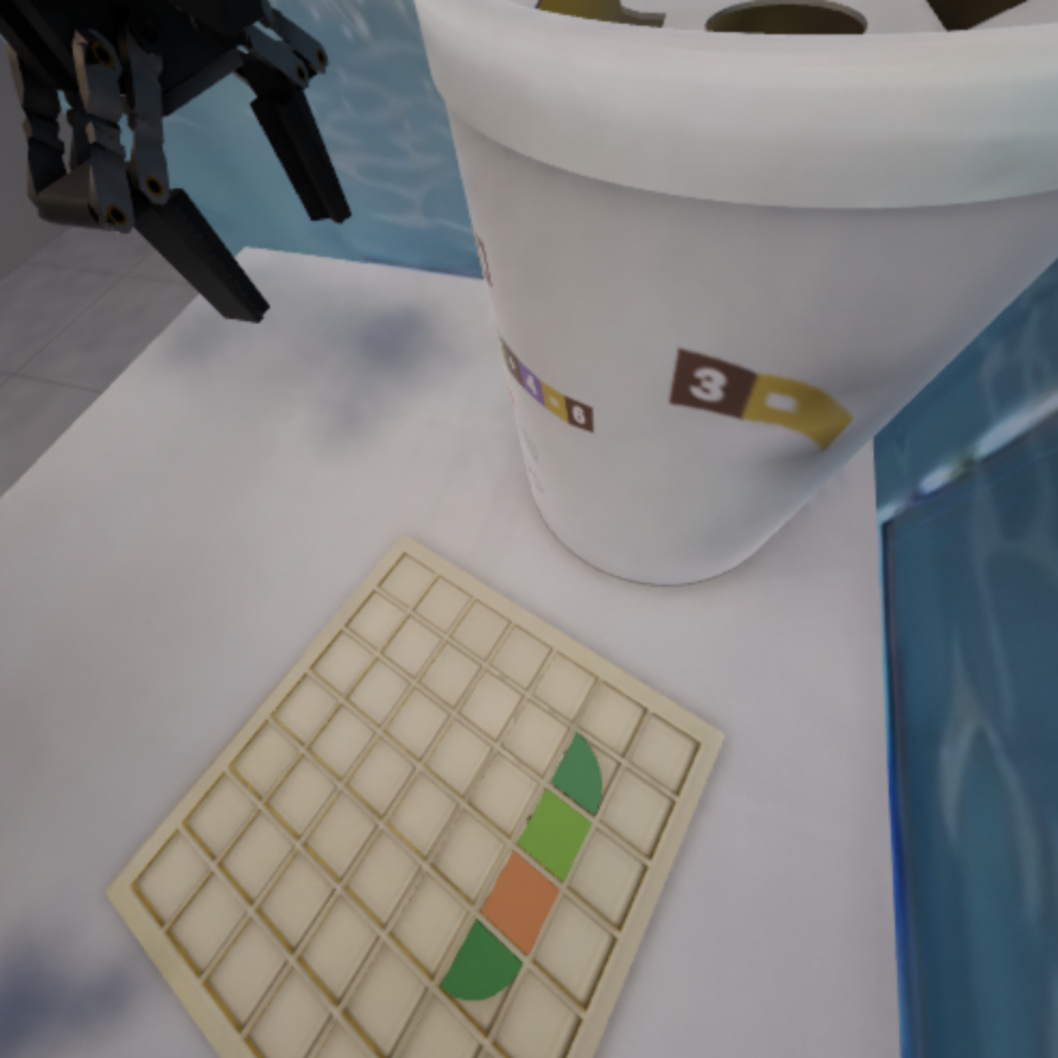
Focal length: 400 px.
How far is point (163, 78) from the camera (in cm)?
15.3
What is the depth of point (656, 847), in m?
0.19
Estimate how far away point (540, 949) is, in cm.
17.6
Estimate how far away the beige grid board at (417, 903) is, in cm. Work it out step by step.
Physical size: about 22.5 cm
Opposite edges: (203, 769), (607, 1021)
Size in pixels = sqrt((607 - 203)^2 + (1021 - 769)^2) = 476 px
Depth = focal length * physical size / size in pixels = 400 * 22.5 / 476 = 18.9 cm
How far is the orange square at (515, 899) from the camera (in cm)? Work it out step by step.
Physical size: about 2.6 cm
Opposite edges: (492, 887), (546, 916)
Size in pixels = sqrt((546 - 492)^2 + (916 - 887)^2) = 61 px
Depth = focal length * physical size / size in pixels = 400 * 2.6 / 61 = 17.0 cm
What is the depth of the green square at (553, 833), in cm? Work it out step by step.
Physical size: about 2.7 cm
Opposite edges: (529, 820), (580, 848)
Size in pixels = sqrt((580 - 529)^2 + (848 - 820)^2) = 58 px
Depth = focal length * physical size / size in pixels = 400 * 2.7 / 58 = 18.6 cm
